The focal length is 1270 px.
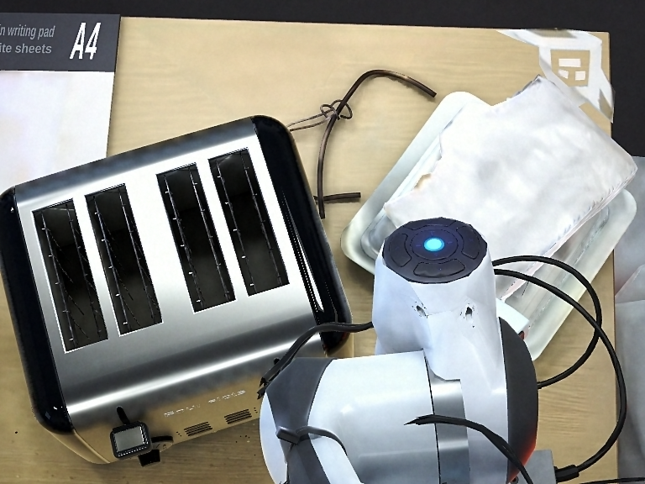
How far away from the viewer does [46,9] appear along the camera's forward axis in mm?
2263

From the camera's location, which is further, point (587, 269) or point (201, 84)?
point (201, 84)

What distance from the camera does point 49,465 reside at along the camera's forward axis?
1.25 meters

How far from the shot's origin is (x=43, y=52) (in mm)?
1388

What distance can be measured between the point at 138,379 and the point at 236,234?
8.35 inches

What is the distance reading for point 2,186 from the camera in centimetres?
133.8

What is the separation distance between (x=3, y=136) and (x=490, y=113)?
1.695 ft

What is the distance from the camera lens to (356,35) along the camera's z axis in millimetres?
1388

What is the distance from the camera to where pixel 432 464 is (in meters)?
0.81

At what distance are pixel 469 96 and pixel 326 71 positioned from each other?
162mm

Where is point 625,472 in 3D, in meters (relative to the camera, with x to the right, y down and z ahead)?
(0.327, 0.249, 1.368)

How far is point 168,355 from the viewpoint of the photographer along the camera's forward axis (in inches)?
42.71

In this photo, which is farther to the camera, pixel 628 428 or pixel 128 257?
pixel 628 428

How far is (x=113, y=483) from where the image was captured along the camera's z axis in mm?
1237

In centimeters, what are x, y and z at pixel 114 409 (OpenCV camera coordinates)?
(-17.8, 14.3, 108.4)

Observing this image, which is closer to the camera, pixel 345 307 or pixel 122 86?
pixel 345 307

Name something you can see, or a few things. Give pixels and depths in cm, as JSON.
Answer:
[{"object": "white tray", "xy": [355, 228], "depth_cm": 127.9}]

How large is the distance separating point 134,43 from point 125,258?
285mm
